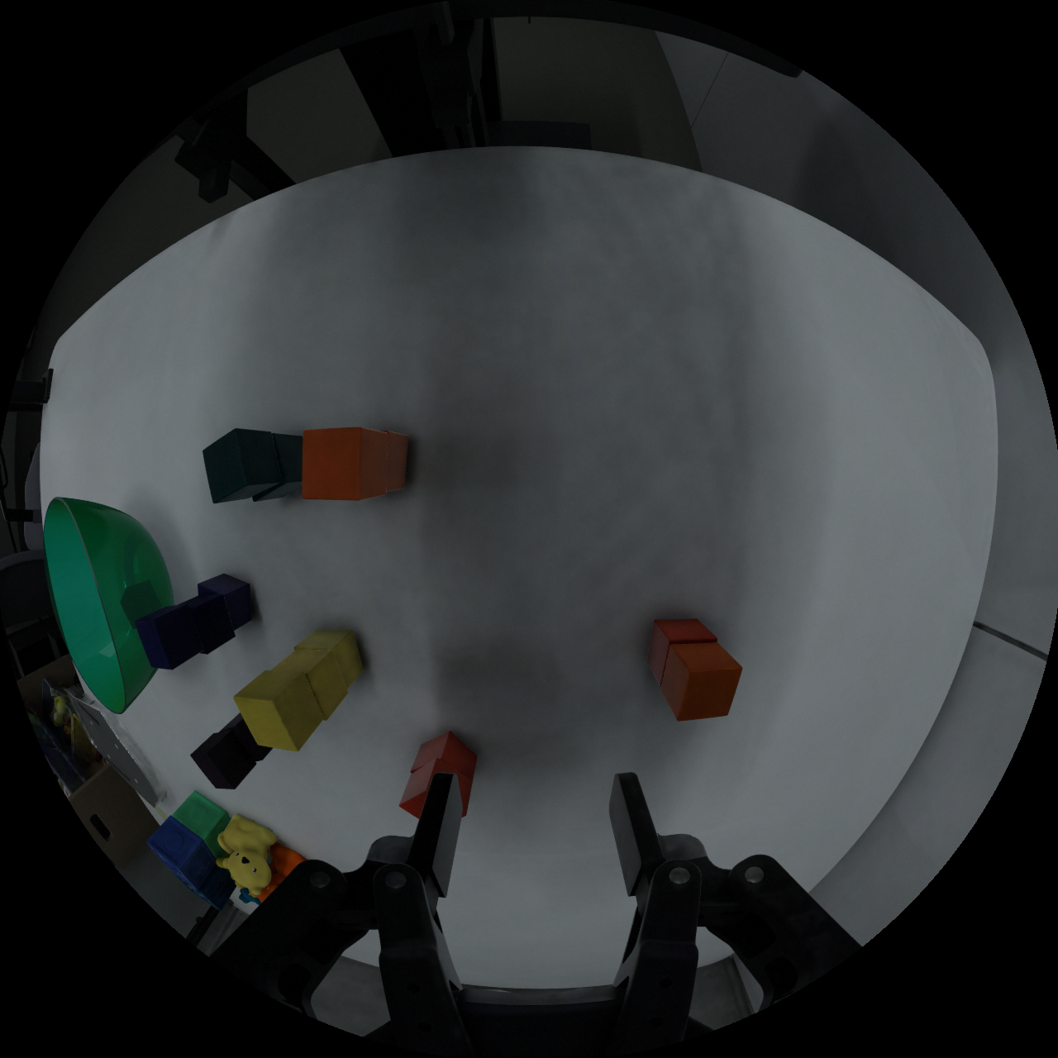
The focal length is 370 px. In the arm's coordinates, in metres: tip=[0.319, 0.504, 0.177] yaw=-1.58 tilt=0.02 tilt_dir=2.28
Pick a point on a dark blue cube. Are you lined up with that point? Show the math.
Dark blue cube: pixel (222, 630)
Spot straight below the gripper: (534, 668)
Offset right in the picture ≈ -0.168 m
Offset up in the picture ≈ 0.023 m
Picture right, in the arm's axes = (cos(yaw), sin(yaw)) = (cos(-1.58), sin(-1.58)) = (-0.009, -1.000)
Picture up, in the arm's axes = (-sin(yaw), cos(yaw)) = (1.000, -0.009)
Move = offset right × picture right + offset up × picture up = -0.168 × (-0.009, -1.000) + 0.023 × (1.000, -0.009) = (0.025, 0.168) m
Goal = tip + move = (0.319, 0.504) + (0.025, 0.168) = (0.344, 0.672) m
Distance to move = √(0.025² + 0.168²) = 0.170 m
Lined up (within 0.02 m)? 0.170 ≥ 0.02, so no
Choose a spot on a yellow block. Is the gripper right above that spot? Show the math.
Yellow block: pixel (349, 647)
Spot straight below the gripper: (534, 668)
Offset right in the picture ≈ -0.098 m
Offset up in the picture ≈ 0.012 m
Picture right, in the arm's axes = (cos(yaw), sin(yaw)) = (cos(-1.58), sin(-1.58)) = (-0.009, -1.000)
Picture up, in the arm's axes = (-sin(yaw), cos(yaw)) = (1.000, -0.009)
Move = offset right × picture right + offset up × picture up = -0.098 × (-0.009, -1.000) + 0.012 × (1.000, -0.009) = (0.013, 0.098) m
Goal = tip + move = (0.319, 0.504) + (0.013, 0.098) = (0.332, 0.602) m
Distance to move = √(0.013² + 0.098²) = 0.099 m
Lined up (within 0.02 m)? 0.099 ≥ 0.02, so no
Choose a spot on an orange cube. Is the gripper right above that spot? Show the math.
Orange cube: pixel (348, 474)
Spot straight below the gripper: (534, 668)
Offset right in the picture ≈ -0.064 m
Offset up in the picture ≈ 0.101 m
Picture right, in the arm's axes = (cos(yaw), sin(yaw)) = (cos(-1.58), sin(-1.58)) = (-0.009, -1.000)
Picture up, in the arm's axes = (-sin(yaw), cos(yaw)) = (1.000, -0.009)
Move = offset right × picture right + offset up × picture up = -0.064 × (-0.009, -1.000) + 0.101 × (1.000, -0.009) = (0.102, 0.063) m
Goal = tip + move = (0.319, 0.504) + (0.102, 0.063) = (0.421, 0.567) m
Distance to move = √(0.102² + 0.063²) = 0.120 m
Lined up (within 0.02 m)? 0.120 ≥ 0.02, so no
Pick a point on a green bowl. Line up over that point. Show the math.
Green bowl: pixel (121, 559)
Spot straight below the gripper: (534, 668)
Offset right in the picture ≈ -0.241 m
Offset up in the picture ≈ 0.065 m
Picture right, in the arm's axes = (cos(yaw), sin(yaw)) = (cos(-1.58), sin(-1.58)) = (-0.009, -1.000)
Picture up, in the arm's axes = (-sin(yaw), cos(yaw)) = (1.000, -0.009)
Move = offset right × picture right + offset up × picture up = -0.241 × (-0.009, -1.000) + 0.065 × (1.000, -0.009) = (0.067, 0.240) m
Goal = tip + move = (0.319, 0.504) + (0.067, 0.240) = (0.386, 0.744) m
Distance to move = √(0.067² + 0.240²) = 0.249 m
Lined up already (within 0.02 m)? 0.249 ≥ 0.02, so no
